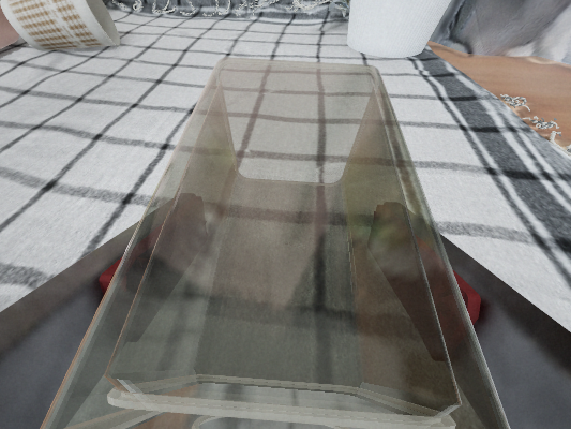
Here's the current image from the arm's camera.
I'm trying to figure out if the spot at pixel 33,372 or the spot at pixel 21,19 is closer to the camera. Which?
The spot at pixel 33,372.
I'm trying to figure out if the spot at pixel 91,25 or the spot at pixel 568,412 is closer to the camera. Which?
The spot at pixel 568,412.
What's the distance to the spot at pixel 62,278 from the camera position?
~0.033m.
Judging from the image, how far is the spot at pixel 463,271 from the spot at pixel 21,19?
~0.476m.
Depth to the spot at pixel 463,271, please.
~0.039m.
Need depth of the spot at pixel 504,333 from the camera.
~0.031m.
